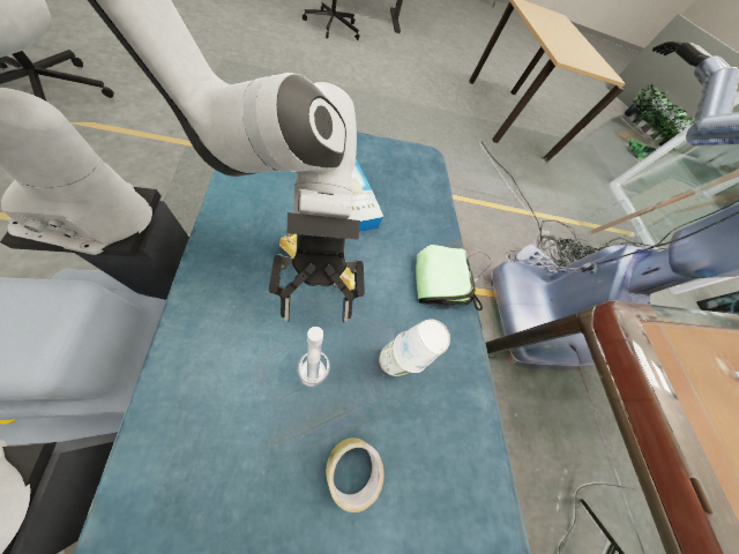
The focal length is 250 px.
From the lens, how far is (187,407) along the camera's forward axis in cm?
43.4

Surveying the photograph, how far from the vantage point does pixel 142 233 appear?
1.780 ft

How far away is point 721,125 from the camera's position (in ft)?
2.253

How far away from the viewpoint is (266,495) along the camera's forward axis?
40.8 centimetres

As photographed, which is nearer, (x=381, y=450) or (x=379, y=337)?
(x=381, y=450)

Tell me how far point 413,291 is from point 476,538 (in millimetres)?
483

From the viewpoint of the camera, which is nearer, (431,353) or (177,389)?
(431,353)

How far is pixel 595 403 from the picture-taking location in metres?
1.496

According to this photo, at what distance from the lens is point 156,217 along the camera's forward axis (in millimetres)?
574

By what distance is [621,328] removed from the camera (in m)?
0.771

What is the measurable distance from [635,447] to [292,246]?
1093mm

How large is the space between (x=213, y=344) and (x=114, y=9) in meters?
0.461

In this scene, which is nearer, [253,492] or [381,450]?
[253,492]

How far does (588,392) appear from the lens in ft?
4.974

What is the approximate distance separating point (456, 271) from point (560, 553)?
4.894 feet

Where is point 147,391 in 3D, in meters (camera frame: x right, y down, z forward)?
(-0.386, 0.200, 0.431)

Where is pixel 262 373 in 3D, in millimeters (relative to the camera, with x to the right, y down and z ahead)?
(-208, 188, 484)
